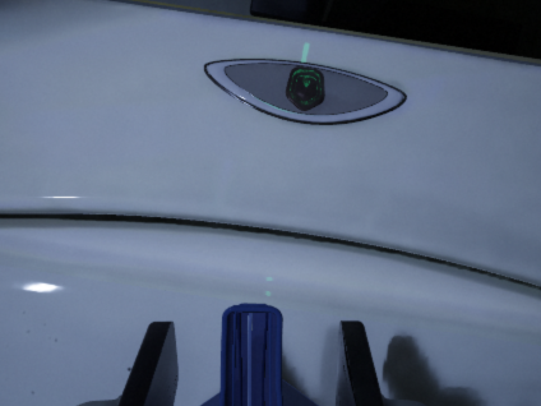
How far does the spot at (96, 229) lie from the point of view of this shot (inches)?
About 8.4 inches.

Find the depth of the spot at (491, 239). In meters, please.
About 0.206 meters.

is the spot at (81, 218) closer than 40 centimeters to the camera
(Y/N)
Y.

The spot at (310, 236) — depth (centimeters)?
About 22.1 centimeters.

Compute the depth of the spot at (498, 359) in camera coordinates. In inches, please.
About 7.8 inches.

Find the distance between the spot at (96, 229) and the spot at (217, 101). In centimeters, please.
About 8.0 centimeters.

